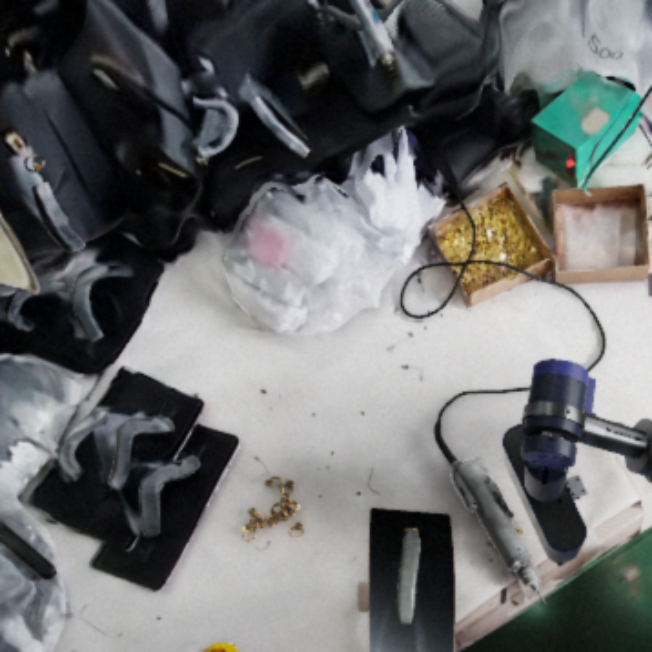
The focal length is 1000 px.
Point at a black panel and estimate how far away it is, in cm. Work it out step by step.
Position in the image: (166, 541)
Edges: (125, 578), (214, 430)
Size in the image = √((214 − 125)² + (578 − 430)²) = 173 px
Physical size ≈ 23.2 cm
Depth = focal length × physical size / size in the image = 1000 × 23.2 / 173 = 134.1 cm
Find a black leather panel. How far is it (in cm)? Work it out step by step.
Position in the image: (414, 616)
Edges: (357, 602), (455, 602)
Size in the image = 455 − 357 = 98 px
Physical size ≈ 12.7 cm
Depth = focal length × physical size / size in the image = 1000 × 12.7 / 98 = 129.6 cm
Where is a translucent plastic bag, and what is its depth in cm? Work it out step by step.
Position in the image: (330, 252)
Edges: (231, 292), (431, 188)
Size in the image = √((431 − 231)² + (292 − 188)²) = 225 px
Physical size ≈ 34.3 cm
Depth = focal length × physical size / size in the image = 1000 × 34.3 / 225 = 152.4 cm
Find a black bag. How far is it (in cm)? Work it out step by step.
Position in the image: (141, 122)
Edges: (82, 108), (184, 63)
Size in the image = √((184 − 82)² + (108 − 63)²) = 111 px
Physical size ≈ 17.2 cm
Depth = focal length × physical size / size in the image = 1000 × 17.2 / 111 = 155.0 cm
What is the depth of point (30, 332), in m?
1.503
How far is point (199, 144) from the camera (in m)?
1.467
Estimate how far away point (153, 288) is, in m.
1.550
